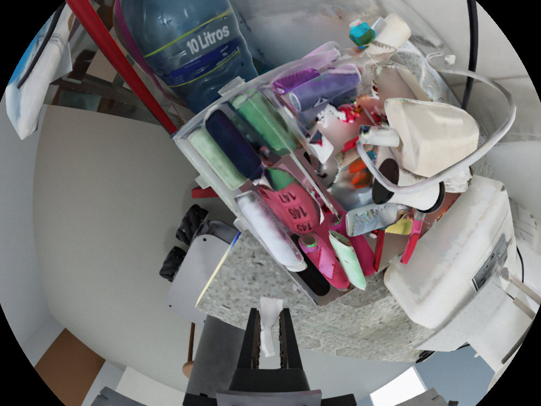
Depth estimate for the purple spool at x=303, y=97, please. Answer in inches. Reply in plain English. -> Roughly 3.7 inches from the viewpoint.
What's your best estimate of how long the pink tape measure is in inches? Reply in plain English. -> Roughly 1.8 inches at its longest.
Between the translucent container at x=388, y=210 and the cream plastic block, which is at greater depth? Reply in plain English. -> That's the translucent container.
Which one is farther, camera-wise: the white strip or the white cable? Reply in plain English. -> The more distant is the white strip.
